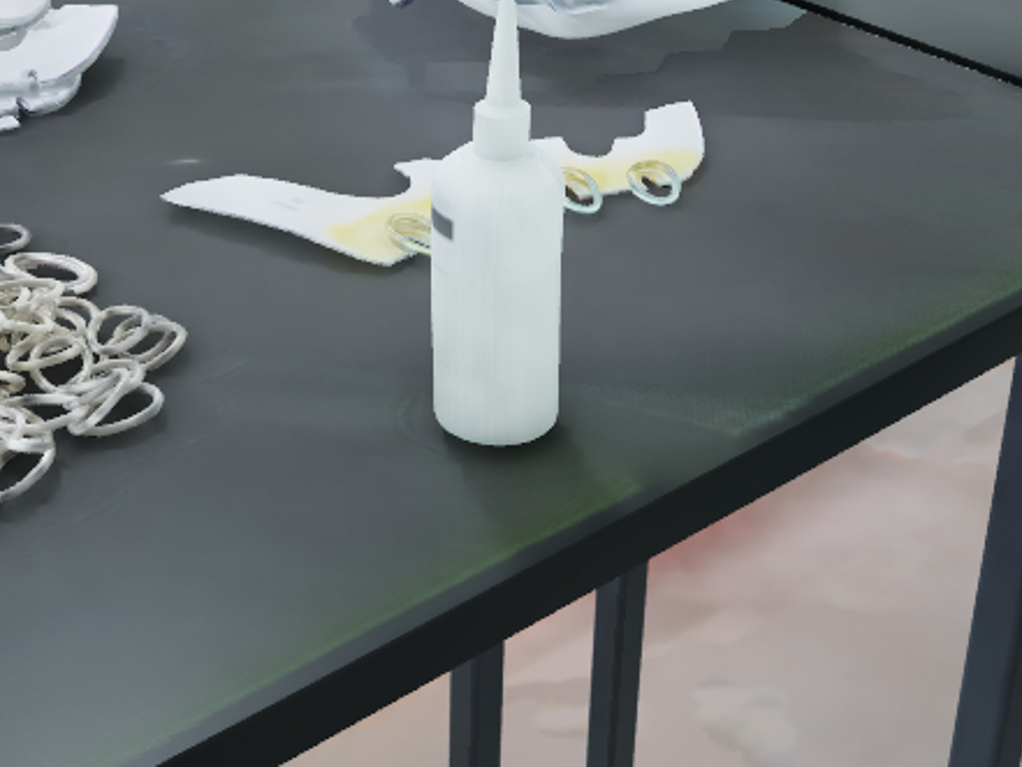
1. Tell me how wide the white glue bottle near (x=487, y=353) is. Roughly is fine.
~4 cm
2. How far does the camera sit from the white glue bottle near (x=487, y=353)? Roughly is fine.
~61 cm
